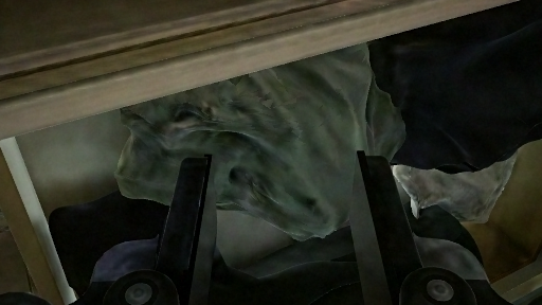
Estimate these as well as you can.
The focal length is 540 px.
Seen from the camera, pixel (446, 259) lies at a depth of 10.2 cm.
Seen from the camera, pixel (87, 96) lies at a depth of 24.9 cm.
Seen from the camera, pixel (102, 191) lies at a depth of 50.0 cm.
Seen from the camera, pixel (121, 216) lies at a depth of 45.6 cm.
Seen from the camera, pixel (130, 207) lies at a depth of 46.2 cm.
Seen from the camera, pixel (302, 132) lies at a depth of 36.5 cm.
